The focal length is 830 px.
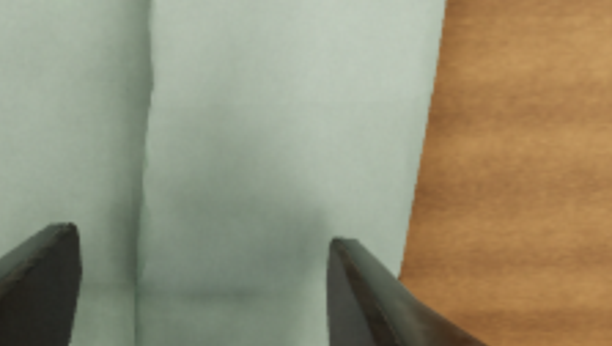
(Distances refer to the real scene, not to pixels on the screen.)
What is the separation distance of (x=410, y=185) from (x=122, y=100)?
2.23 inches

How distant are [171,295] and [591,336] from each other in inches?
3.99

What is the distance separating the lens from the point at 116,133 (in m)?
0.152

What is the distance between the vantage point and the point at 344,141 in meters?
0.148

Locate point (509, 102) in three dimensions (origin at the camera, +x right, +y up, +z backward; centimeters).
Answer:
(3.9, 1.4, -16.8)

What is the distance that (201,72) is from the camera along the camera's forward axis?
136mm

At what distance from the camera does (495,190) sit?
178 mm

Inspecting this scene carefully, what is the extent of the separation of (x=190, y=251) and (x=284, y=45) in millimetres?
46

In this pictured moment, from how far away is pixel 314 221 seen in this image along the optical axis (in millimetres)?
159

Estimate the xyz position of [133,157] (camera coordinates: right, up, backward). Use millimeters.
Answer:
(-33, 3, -155)

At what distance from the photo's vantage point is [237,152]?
146mm

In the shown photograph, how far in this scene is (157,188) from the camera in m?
0.148

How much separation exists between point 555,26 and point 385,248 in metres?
0.053

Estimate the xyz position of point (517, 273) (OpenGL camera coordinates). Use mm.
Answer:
(46, -22, -190)

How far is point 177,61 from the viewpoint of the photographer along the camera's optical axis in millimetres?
134

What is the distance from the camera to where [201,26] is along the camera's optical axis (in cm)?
13.2

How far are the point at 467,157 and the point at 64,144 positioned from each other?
0.265ft
